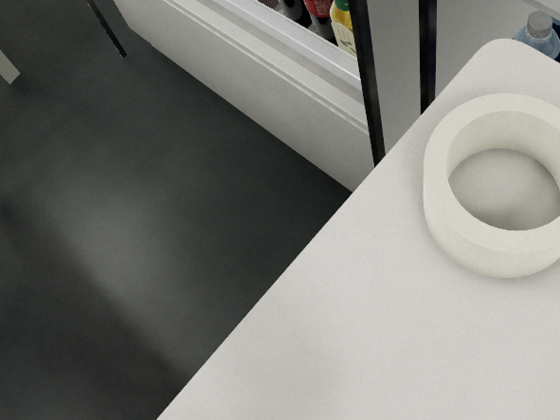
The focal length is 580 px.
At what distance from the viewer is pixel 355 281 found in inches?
13.82

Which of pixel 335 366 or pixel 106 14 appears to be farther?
pixel 106 14

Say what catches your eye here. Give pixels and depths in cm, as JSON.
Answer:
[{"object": "white tape roll", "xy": [504, 257], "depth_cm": 29.6}]

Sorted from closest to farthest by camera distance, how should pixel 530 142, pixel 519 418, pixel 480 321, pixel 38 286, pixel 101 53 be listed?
pixel 519 418 < pixel 480 321 < pixel 530 142 < pixel 38 286 < pixel 101 53

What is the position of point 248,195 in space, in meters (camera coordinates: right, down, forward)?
(-0.068, -0.030, 1.255)

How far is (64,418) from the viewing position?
3.750 feet

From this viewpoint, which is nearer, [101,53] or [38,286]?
[38,286]

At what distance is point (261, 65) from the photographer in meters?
0.927

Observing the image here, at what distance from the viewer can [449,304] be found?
331 mm

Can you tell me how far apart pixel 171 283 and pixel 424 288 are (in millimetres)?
937

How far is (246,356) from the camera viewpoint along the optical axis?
348mm

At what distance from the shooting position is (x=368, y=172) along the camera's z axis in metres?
0.954

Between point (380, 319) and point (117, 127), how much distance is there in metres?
1.207

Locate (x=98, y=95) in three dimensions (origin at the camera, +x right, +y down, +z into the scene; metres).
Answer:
(-0.493, -0.297, 1.479)

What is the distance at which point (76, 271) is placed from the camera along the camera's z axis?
1.277 metres

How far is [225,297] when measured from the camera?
1173 millimetres

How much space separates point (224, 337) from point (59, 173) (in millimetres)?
620

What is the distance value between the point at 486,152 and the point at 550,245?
0.100m
